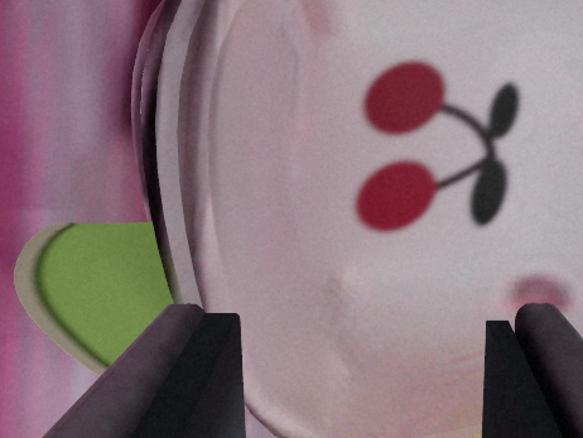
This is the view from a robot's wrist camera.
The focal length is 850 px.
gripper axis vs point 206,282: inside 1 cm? No
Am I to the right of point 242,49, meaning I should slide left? Yes
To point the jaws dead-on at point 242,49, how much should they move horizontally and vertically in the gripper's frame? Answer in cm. Left by 2.2 cm and up by 3.2 cm
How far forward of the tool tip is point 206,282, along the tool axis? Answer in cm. ~5.9 cm
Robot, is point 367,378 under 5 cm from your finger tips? No
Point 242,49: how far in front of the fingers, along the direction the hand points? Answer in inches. ~3.2 in
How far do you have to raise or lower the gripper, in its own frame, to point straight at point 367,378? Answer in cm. Down by 3.5 cm
